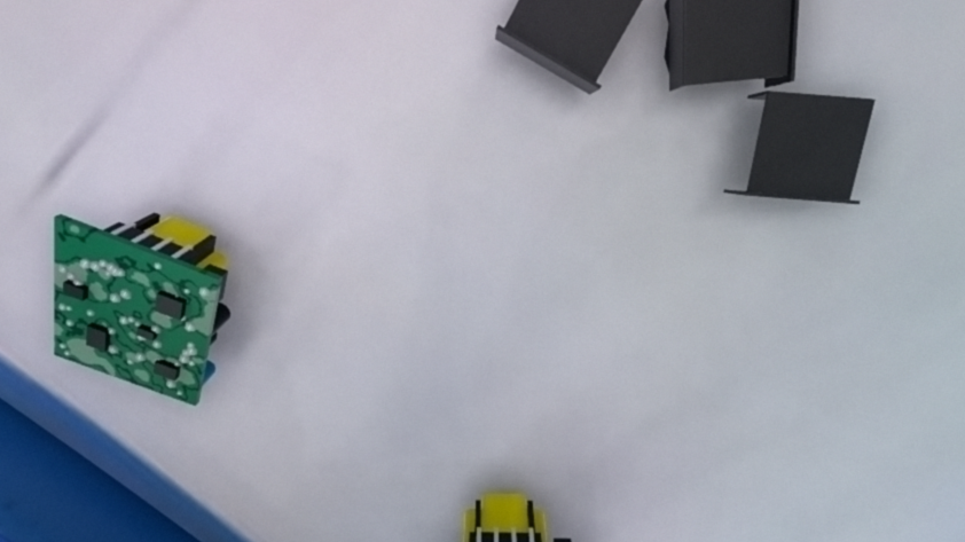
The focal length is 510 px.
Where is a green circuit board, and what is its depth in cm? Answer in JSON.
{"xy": [141, 320], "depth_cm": 10.5}
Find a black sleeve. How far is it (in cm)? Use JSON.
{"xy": [806, 133], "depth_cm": 10.2}
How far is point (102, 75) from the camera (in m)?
0.111
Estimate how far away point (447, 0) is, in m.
0.109
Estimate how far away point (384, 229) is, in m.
0.121
